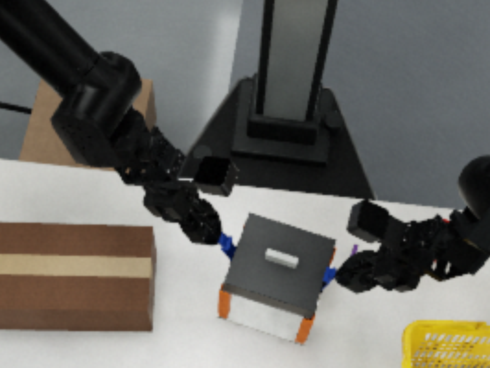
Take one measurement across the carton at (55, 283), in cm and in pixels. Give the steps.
Real size ≈ 19.1 cm
Edge pixels: (54, 330), (57, 222)
Size in pixels = √((57 - 54)² + (330 - 222)²) = 108 px
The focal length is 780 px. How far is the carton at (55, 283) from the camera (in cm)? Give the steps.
Distance from the camera = focal length · real size / size in pixels = 780 · 19.1 / 108 = 137.9 cm
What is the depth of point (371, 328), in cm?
145.2
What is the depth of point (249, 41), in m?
2.501
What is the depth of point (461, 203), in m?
2.350
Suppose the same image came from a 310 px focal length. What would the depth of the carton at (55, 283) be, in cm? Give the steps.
Distance from the camera = focal length · real size / size in pixels = 310 · 19.1 / 108 = 54.8 cm
